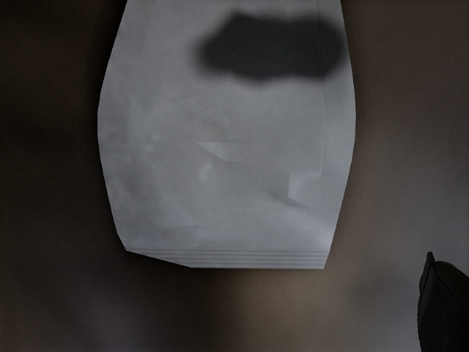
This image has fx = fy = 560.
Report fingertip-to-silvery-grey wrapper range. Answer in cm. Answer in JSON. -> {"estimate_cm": 3.5}
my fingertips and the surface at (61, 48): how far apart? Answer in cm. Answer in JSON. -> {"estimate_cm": 6.2}
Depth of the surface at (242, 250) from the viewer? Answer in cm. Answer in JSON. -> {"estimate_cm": 15.4}
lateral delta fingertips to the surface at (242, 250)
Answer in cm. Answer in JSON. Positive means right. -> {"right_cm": 1.0}
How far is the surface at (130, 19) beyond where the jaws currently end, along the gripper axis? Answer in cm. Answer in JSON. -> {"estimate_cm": 3.1}
